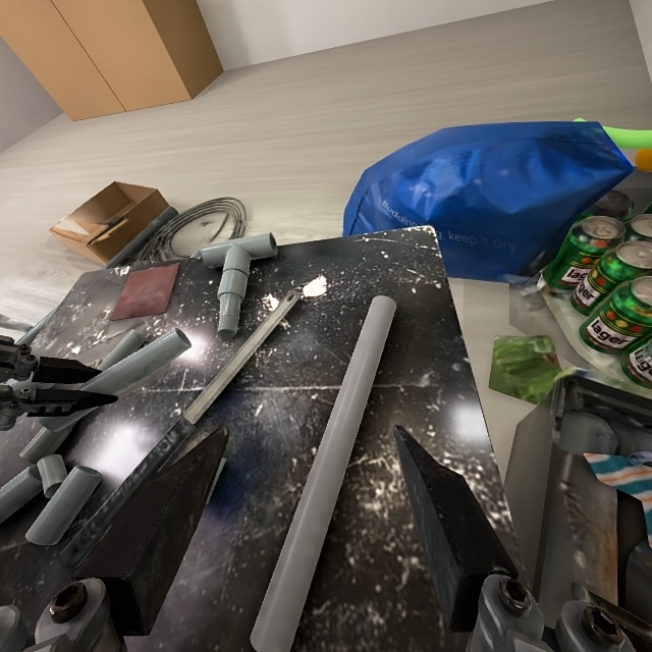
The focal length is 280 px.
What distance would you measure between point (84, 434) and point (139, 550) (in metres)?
0.349

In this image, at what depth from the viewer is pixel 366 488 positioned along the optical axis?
23.0cm

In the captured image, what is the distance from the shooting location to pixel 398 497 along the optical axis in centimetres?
22.2

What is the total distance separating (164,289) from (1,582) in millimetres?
335

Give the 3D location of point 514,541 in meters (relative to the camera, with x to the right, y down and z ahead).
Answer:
(0.131, 0.149, 0.194)

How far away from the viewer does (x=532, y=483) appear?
1.002 feet

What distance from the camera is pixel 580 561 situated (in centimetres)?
25.6

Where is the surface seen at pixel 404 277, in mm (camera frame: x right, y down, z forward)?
(96, -59, 342)

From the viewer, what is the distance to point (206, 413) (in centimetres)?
29.9

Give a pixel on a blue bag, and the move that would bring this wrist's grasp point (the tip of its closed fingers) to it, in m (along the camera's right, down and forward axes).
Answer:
(517, 193), offset (0.274, -0.229, 0.270)

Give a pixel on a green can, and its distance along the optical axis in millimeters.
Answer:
[587, 239], 417 millimeters

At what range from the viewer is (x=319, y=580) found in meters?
0.205

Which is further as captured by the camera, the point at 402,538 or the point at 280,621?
the point at 402,538

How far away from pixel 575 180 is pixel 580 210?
0.146ft

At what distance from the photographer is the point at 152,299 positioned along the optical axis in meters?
0.418

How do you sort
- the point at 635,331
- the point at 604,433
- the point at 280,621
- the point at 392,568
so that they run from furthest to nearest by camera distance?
the point at 635,331 → the point at 604,433 → the point at 392,568 → the point at 280,621

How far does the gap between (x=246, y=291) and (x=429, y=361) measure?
253mm

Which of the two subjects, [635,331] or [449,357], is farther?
[635,331]

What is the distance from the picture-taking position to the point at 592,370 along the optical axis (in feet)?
1.434

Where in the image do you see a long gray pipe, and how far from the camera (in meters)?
(348, 401), 0.245 meters
